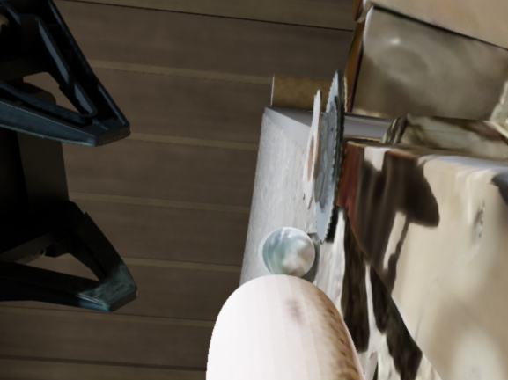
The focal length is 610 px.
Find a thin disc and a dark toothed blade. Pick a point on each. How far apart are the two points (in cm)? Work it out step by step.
Thin disc: at (308, 186), depth ≈ 63.6 cm
Dark toothed blade: at (335, 91), depth ≈ 62.4 cm
Offset in the image plane ≈ 9.8 cm
Depth offset = 63.6 − 62.4 = 1.2 cm
Total distance = √(offset in the image plane² + depth offset²) = √(9.8² + 1.2²) = 9.9 cm
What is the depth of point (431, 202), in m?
0.268
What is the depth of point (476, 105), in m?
0.544
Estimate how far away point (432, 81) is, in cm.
53.5
